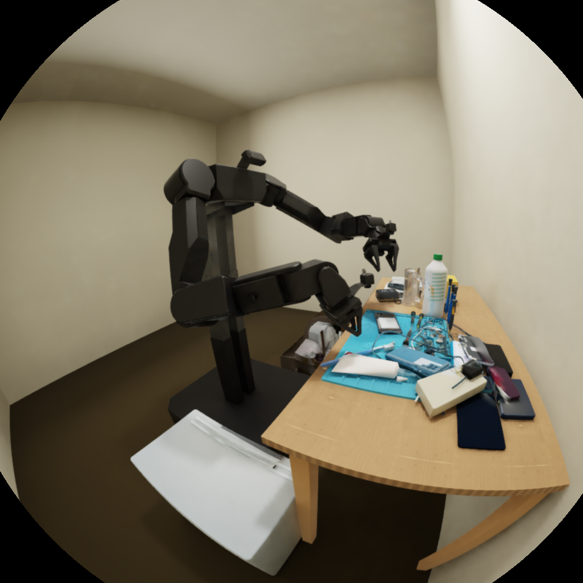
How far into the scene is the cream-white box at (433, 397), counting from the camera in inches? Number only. 13.8
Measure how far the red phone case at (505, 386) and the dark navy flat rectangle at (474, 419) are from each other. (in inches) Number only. 4.8
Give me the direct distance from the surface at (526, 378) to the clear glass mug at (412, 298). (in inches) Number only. 21.6
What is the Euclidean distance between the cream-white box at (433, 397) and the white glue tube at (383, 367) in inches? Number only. 5.2
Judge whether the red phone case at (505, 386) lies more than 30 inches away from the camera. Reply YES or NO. NO
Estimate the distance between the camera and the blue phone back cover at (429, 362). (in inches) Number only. 17.8
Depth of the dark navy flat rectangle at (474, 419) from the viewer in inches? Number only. 11.7
